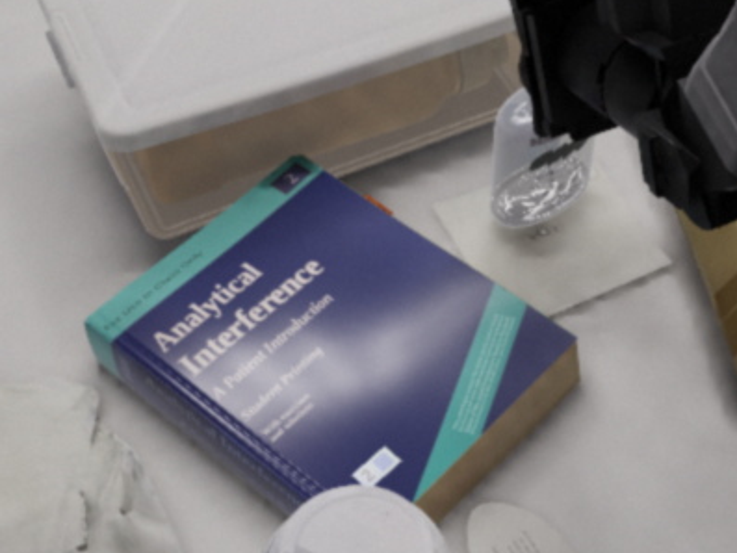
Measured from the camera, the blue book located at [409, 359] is 94 centimeters away.
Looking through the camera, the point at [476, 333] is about 95 centimeters away.
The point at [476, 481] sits 93 centimeters from the camera.
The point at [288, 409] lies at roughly 93 centimeters from the camera.
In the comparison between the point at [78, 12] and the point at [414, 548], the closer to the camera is the point at [414, 548].
